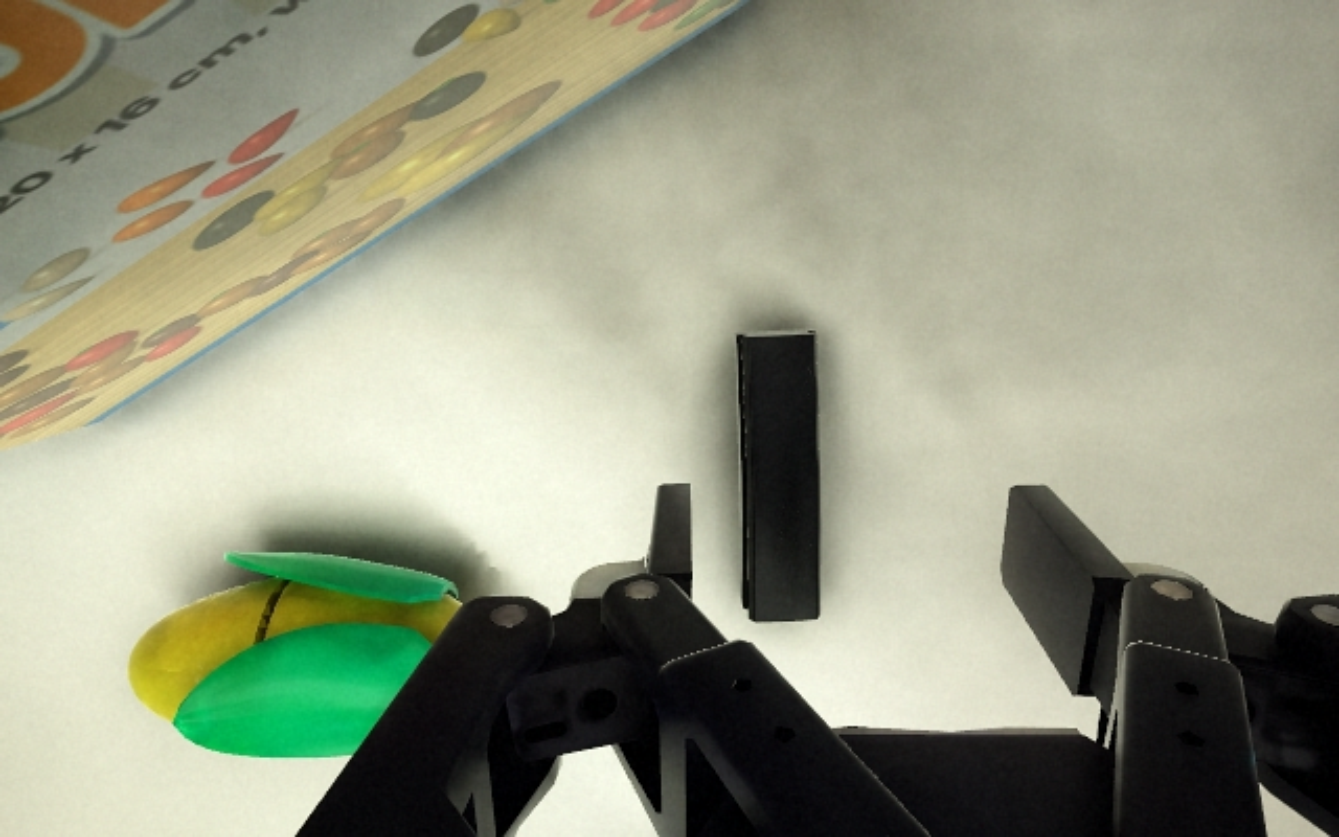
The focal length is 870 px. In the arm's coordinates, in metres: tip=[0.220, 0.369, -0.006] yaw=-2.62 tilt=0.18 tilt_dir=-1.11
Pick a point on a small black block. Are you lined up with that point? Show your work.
Small black block: at (781, 499)
Spot straight below the gripper: (820, 479)
Error right in the picture: about -0.009 m
Error up in the picture: about -0.004 m
Picture right, in the arm's axes = (cos(yaw), sin(yaw)) = (cos(-2.62), sin(-2.62)) = (-0.867, -0.498)
Picture up, in the arm's axes = (-sin(yaw), cos(yaw)) = (0.498, -0.867)
Move = error right * picture right + error up * picture up = -0.009 * (-0.867, -0.498) + (-0.004) * (0.498, -0.867) = (0.006, 0.008) m
New position = tip + move = (0.220, 0.369) + (0.006, 0.008) = (0.226, 0.377) m
Distance to move = sqrt(0.006^2 + 0.008^2) = 0.010 m
Lined up (within 0.02 m)? 0.010 < 0.02, so yes
